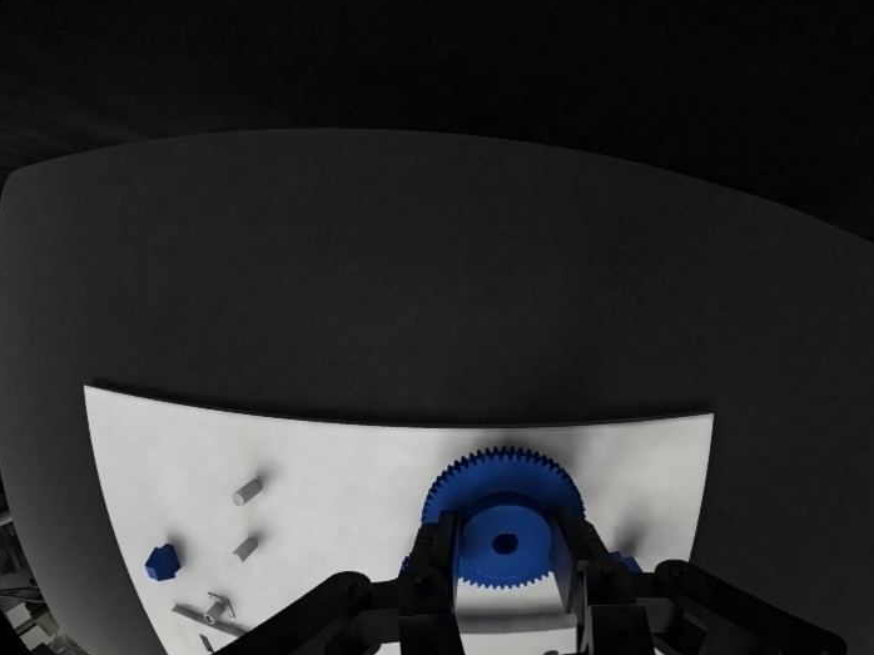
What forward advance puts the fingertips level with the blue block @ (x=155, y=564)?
~0.020m
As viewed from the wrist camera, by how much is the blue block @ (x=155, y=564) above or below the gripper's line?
0.072m down
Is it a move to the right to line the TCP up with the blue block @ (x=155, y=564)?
No
